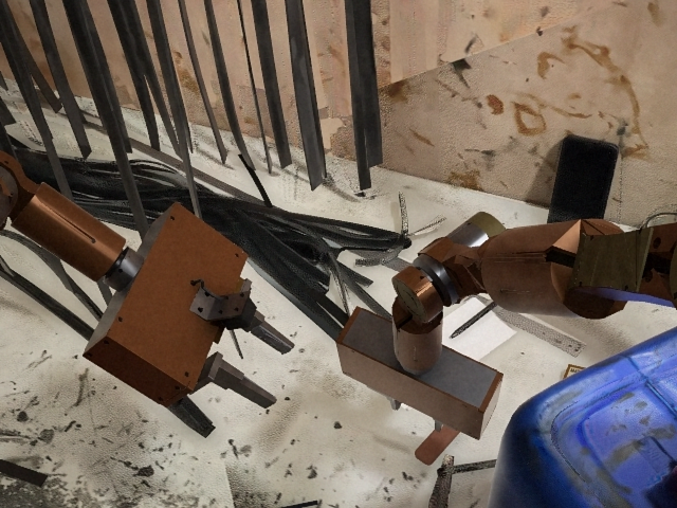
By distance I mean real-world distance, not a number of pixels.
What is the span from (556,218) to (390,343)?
475mm

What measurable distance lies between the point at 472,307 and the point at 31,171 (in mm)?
736

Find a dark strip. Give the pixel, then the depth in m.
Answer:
(94, 72), 0.807 m

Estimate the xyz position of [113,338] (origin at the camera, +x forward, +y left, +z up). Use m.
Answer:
(0.678, 0.172, -0.064)

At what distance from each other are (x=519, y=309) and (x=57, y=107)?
115.3cm

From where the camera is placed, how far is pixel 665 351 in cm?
64.9

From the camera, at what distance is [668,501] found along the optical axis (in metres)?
0.569

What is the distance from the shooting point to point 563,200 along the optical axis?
1212 millimetres

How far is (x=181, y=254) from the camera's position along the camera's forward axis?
2.487 feet

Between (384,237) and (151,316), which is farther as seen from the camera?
(384,237)

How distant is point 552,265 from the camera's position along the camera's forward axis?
1.684 ft

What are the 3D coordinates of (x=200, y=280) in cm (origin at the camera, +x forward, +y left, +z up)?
(74.6, 11.6, -2.3)

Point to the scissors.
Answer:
(436, 502)

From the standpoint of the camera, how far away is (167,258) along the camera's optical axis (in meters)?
0.746

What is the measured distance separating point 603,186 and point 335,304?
389mm

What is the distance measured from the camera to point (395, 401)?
957 mm

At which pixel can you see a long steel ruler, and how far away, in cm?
(548,330), 112.4 cm

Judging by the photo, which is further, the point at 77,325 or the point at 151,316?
the point at 77,325

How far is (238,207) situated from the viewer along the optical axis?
1316mm

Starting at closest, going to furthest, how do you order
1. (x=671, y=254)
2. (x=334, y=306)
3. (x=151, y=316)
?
(x=671, y=254)
(x=151, y=316)
(x=334, y=306)
